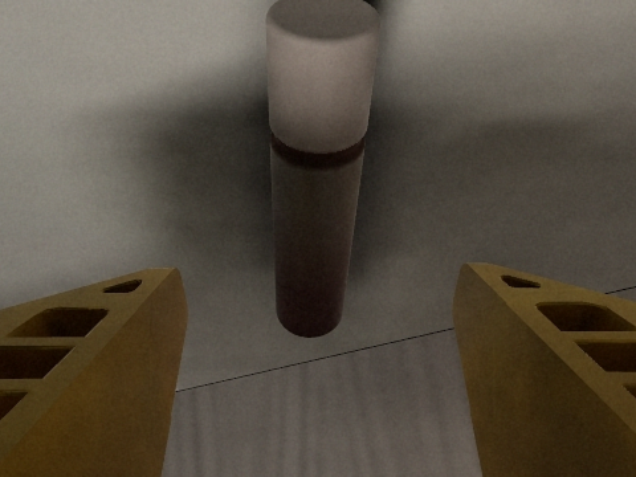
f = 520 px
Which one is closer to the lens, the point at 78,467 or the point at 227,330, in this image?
point at 78,467
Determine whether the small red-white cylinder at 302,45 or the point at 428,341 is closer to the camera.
small red-white cylinder at 302,45
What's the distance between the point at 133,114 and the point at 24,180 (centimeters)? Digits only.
3.8
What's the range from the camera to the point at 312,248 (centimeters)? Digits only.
11.8
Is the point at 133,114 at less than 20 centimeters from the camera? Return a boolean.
True
